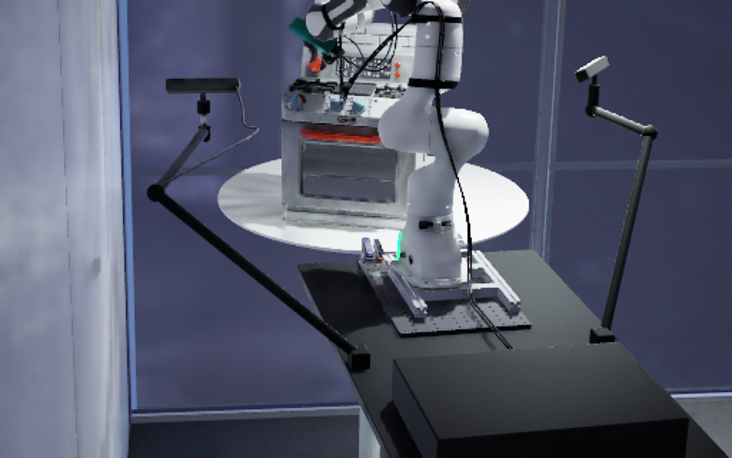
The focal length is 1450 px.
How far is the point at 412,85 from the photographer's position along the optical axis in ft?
10.95

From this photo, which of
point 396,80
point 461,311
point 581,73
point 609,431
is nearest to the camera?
point 609,431

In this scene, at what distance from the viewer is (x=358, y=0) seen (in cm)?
355.5

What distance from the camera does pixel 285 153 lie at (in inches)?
155.49

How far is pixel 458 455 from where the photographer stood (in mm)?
2585

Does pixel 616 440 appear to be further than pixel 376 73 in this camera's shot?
No

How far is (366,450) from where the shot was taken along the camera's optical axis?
4499mm

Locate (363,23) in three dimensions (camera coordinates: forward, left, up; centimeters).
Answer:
(374.7, 0.6, 53.1)

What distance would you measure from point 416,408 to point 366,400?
224 mm

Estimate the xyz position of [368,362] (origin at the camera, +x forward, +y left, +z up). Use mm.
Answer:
(3048, -5, -281)

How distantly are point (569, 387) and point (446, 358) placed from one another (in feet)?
0.85

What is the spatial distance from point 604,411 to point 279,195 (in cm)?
175.7

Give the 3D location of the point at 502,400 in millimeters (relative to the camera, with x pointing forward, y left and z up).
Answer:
(2722, -257, -321)

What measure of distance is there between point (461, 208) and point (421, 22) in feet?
3.12

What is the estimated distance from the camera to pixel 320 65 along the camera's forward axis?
13.107 feet

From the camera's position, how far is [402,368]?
284.6cm

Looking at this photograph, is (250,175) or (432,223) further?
(250,175)

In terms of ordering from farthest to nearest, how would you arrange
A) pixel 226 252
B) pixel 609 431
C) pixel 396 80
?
pixel 396 80
pixel 226 252
pixel 609 431

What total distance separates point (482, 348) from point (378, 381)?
11.37 inches

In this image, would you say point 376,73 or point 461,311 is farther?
point 376,73

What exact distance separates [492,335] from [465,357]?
0.34 meters

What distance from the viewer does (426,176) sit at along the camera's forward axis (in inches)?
132.73

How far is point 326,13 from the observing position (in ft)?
11.98
